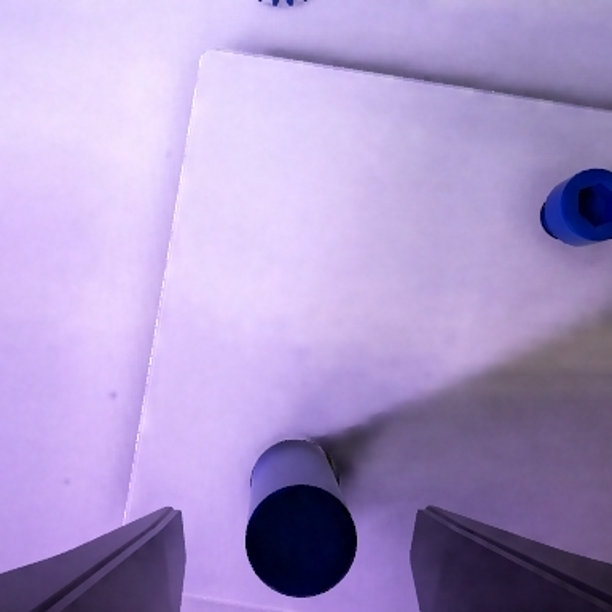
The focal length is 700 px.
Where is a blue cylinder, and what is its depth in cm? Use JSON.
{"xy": [303, 491], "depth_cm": 9.9}
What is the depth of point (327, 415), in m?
0.135
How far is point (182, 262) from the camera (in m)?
0.136
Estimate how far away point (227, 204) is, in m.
0.136
